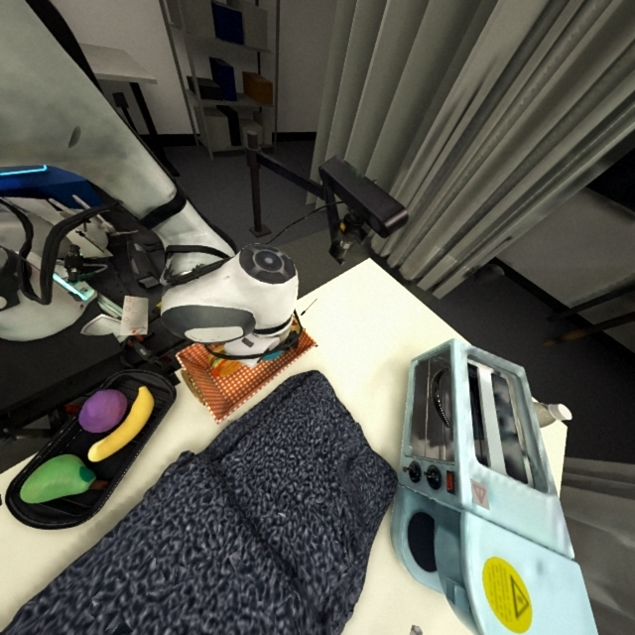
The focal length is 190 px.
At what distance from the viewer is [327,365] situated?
0.565m

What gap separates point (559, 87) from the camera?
3.149 feet

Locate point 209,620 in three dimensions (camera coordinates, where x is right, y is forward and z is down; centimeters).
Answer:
(-15.3, 26.7, 43.1)

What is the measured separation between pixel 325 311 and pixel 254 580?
1.918ft

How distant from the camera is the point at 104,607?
0.819ft

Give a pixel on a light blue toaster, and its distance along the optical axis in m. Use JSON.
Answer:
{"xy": [512, 522], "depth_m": 0.287}

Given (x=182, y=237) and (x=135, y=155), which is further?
(x=182, y=237)

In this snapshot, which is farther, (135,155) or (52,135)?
(135,155)

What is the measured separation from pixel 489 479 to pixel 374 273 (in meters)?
0.692

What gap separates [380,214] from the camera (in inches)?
9.45

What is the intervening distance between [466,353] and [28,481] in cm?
83.9

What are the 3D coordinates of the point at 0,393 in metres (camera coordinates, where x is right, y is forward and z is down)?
(-0.569, 0.337, 0.136)

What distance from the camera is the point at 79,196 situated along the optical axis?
0.597m

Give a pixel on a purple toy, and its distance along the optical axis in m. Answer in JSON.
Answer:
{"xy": [112, 404], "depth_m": 0.373}

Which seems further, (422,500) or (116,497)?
(422,500)

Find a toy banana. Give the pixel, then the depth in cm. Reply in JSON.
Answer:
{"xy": [133, 427], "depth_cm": 37.8}

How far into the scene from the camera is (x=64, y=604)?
246 millimetres

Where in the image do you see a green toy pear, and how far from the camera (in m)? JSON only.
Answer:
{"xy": [75, 475], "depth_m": 0.325}

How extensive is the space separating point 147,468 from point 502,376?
0.806 m

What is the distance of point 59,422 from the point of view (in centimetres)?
42.4

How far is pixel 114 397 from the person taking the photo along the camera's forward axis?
14.97 inches
